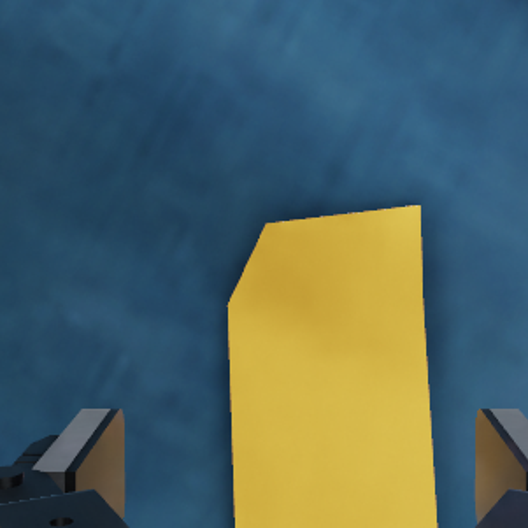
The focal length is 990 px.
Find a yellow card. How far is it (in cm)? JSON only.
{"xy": [328, 358], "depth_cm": 24.5}
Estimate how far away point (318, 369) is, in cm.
24.5
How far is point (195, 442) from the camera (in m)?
0.25
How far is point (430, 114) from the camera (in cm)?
24.6
